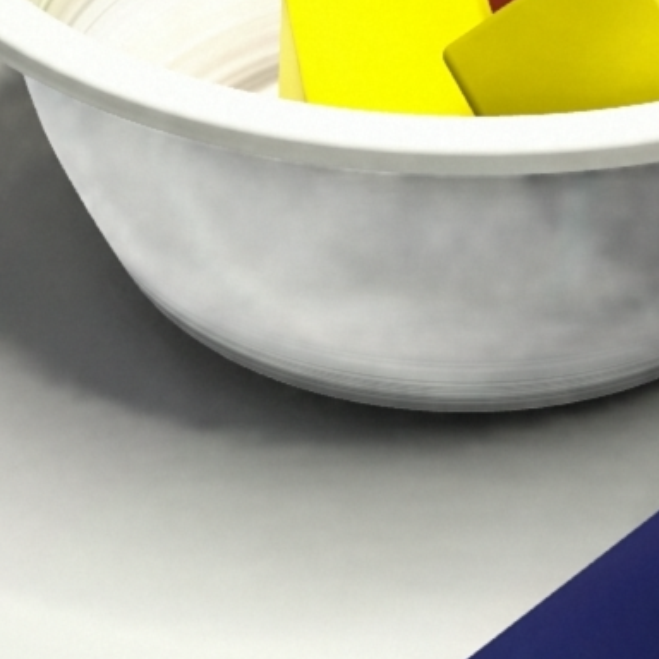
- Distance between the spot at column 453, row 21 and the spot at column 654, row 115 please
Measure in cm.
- 7.4 cm.
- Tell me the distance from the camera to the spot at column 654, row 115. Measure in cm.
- 35.7 cm.
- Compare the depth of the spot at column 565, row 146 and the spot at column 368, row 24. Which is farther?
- The spot at column 368, row 24.
